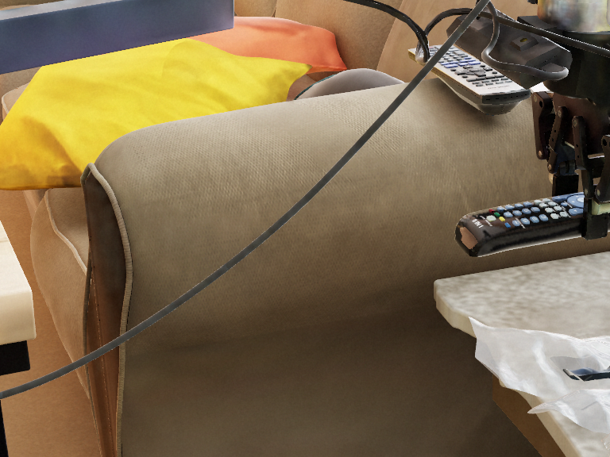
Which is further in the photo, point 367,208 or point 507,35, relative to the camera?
point 367,208

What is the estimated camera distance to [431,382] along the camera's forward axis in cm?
136.6

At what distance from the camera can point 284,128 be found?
3.797 ft

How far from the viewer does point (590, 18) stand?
90.8cm

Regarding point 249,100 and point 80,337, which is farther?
point 249,100

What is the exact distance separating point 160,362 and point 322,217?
22.9 centimetres

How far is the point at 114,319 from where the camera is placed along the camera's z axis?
3.824 feet

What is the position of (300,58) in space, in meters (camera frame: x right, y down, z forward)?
(-0.008, -0.302, 2.127)

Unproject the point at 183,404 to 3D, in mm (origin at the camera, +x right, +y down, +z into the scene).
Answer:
(-127, 185, 1261)

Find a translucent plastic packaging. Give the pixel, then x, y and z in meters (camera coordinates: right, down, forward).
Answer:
[588, 404], at (0.207, 0.128, 0.877)

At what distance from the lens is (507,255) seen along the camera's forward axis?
1.197 meters

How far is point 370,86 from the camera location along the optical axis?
1.624m

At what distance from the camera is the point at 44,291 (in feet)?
5.822

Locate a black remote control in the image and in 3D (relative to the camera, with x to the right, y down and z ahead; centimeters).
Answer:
(564, 211), at (21.6, -1.4, 100.3)

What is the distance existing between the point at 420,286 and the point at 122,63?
0.772 m

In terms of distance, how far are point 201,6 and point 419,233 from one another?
0.616 meters

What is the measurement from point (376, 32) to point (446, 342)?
0.921 m

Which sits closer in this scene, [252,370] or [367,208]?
[367,208]

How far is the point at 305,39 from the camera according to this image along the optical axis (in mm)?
2138
